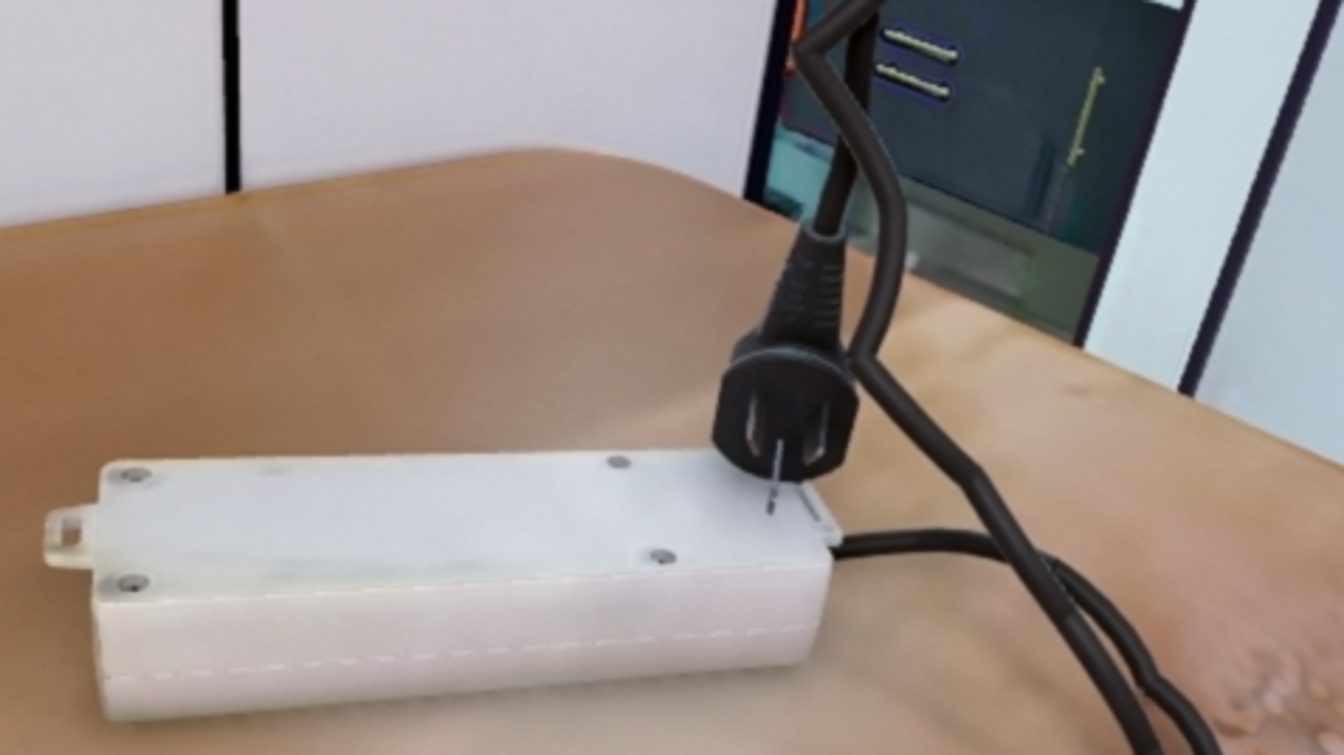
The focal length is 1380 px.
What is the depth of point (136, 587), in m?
0.268
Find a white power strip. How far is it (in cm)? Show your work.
Position in the image: (702, 547)
Edges: (93, 594), (839, 529)
Size in pixels = √((839 − 93)² + (594 − 529)²) = 749 px
True size ≈ 15.9 cm
Distance from the camera = focal length × true size / size in pixels = 1380 × 15.9 / 749 = 29.3 cm
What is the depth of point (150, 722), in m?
0.278
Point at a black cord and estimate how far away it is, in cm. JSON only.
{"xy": [762, 415], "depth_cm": 31.9}
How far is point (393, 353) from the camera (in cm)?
43.5
